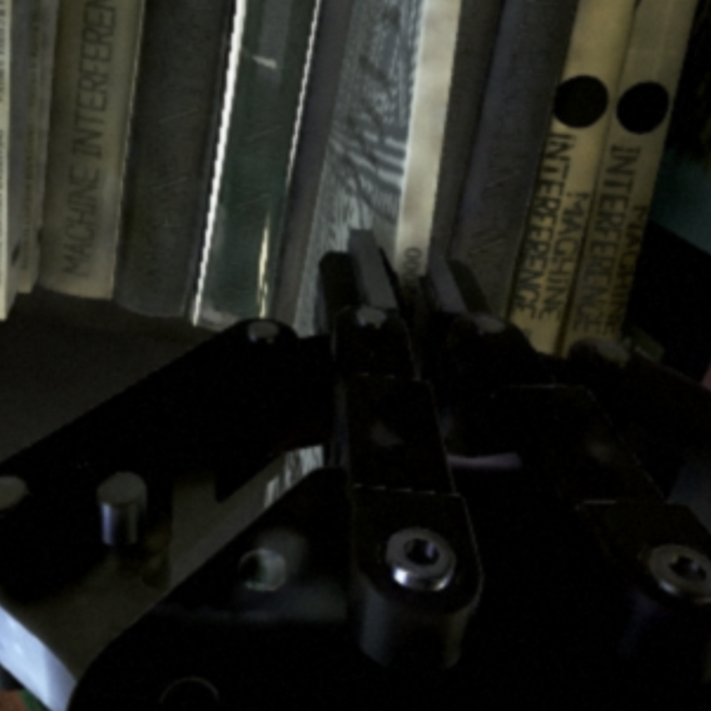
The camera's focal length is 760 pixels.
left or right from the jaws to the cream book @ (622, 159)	Right
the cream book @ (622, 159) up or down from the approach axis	Down
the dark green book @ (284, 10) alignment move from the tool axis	1.9 centimeters left, then 2.4 centimeters up
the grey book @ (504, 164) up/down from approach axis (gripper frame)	4.9 centimeters down
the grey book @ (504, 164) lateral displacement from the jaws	9.1 centimeters right
